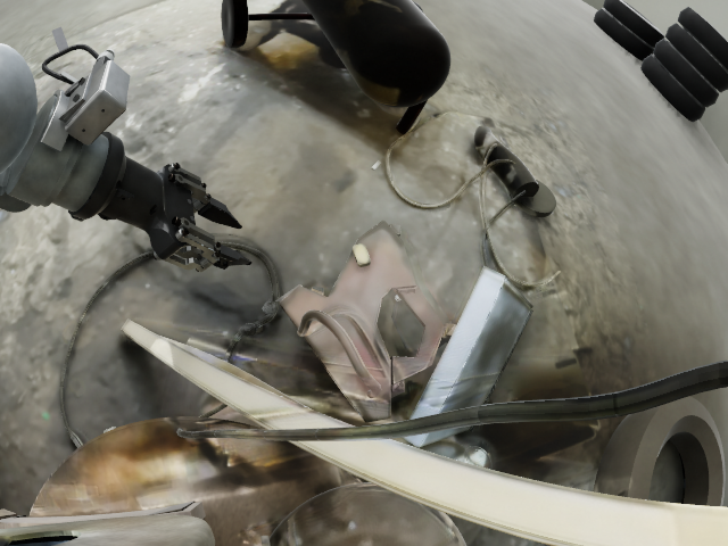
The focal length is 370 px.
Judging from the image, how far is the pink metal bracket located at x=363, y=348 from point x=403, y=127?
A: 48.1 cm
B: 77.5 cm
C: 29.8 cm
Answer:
A: 48.1 cm
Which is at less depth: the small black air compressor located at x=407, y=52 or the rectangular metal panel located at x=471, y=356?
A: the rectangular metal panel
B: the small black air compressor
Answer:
A: the rectangular metal panel
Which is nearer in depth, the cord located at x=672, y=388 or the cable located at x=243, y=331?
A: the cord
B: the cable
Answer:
A: the cord
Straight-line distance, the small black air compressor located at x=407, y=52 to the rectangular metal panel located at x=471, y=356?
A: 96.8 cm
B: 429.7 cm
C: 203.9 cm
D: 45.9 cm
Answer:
D: 45.9 cm
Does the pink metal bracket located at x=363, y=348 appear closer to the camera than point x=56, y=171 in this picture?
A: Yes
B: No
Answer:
B: No
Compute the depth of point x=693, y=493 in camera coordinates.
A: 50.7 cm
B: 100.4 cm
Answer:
A: 50.7 cm
